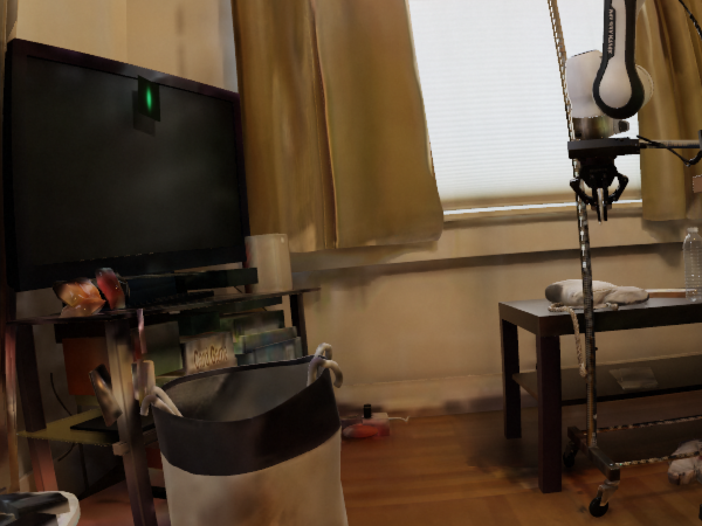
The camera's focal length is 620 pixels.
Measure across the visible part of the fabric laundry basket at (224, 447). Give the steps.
True span ≈ 34.7 cm
Edge pixels: (167, 500), (340, 458)
Span in pixels = √((340 - 167)² + (500 - 458)²) = 178 px
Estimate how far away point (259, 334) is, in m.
1.830
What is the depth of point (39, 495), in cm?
97.0
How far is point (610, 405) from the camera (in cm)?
220.5
